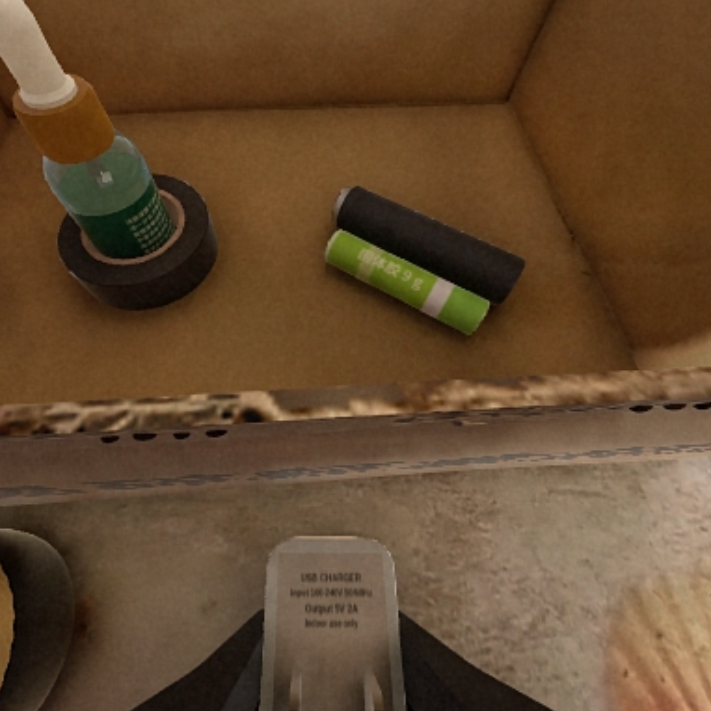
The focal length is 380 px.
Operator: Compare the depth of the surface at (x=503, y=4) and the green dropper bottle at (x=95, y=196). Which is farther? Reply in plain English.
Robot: The surface at (x=503, y=4).
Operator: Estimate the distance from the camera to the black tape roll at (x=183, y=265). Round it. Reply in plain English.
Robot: About 13 centimeters.
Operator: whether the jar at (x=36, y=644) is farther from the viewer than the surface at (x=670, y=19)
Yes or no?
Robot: No
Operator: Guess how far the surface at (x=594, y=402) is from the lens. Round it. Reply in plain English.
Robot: 4 centimeters from the camera.
